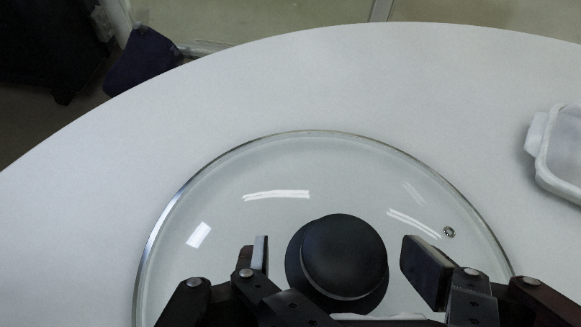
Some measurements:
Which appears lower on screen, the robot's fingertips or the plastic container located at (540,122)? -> In the image, the robot's fingertips appear lower than the plastic container located at (540,122).
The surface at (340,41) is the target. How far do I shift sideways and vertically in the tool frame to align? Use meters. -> To line the gripper up with the surface at (340,41) in its own frame, it should move 0.043 meters to the right and 0.147 meters up.
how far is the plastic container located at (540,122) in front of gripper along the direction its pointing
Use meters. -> In the pointing direction, the distance still to close between the jaws and the plastic container located at (540,122) is 0.105 meters.
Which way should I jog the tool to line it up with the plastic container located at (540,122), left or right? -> To line up with the plastic container located at (540,122), the gripper must shift right.
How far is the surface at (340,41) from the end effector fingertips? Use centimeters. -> The surface at (340,41) is located 26.5 centimeters from the end effector's fingertips.
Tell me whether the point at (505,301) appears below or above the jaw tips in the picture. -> The point at (505,301) appears below the jaw tips in the picture.
